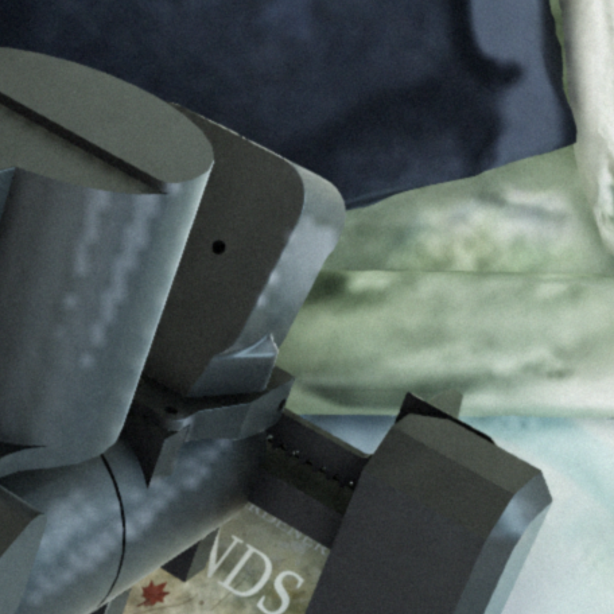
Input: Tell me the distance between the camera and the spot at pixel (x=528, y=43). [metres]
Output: 0.546 m
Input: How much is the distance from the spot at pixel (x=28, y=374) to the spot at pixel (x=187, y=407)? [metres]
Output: 0.077 m
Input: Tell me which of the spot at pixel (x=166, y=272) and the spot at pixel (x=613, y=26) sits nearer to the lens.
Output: the spot at pixel (x=166, y=272)
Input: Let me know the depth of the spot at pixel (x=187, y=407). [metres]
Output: 0.397 m
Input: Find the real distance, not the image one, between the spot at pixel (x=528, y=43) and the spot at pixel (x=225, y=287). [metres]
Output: 0.186 m
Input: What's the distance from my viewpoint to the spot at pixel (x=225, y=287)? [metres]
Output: 0.399 m
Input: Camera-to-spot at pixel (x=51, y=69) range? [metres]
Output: 0.349 m
